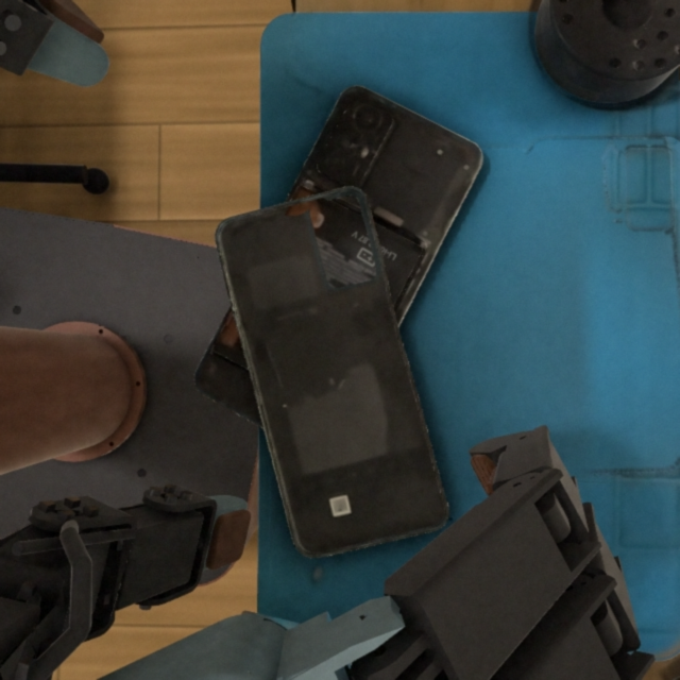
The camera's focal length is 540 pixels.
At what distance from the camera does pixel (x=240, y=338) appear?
9.7 inches
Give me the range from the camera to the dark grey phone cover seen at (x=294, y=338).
9.8 inches
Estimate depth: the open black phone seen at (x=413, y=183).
9.9 inches
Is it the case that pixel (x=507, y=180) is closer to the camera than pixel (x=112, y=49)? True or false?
true
